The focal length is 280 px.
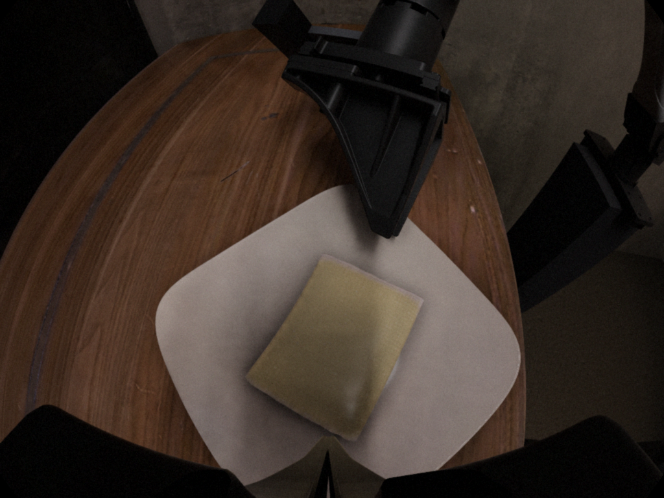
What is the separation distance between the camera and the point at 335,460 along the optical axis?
0.210 ft

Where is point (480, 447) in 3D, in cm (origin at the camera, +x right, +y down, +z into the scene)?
(10.4, 13.9, 13.9)

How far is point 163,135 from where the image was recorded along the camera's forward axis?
1.048 ft

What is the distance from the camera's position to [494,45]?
52.4 centimetres

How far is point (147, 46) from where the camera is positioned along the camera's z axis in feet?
1.794

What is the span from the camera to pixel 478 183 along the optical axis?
10.08 inches

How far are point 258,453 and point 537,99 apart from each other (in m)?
1.045

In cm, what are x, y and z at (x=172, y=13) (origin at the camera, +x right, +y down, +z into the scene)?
(-46.9, -69.3, 50.6)

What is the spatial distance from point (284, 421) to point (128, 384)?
136 millimetres

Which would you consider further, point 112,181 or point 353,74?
point 112,181

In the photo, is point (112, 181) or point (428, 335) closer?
point (428, 335)

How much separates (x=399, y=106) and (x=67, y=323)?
1.144 ft

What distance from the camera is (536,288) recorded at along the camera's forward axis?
1.641 ft

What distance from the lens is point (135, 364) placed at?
0.171 meters

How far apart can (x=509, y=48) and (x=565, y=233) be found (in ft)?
1.853

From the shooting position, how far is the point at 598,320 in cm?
96.8
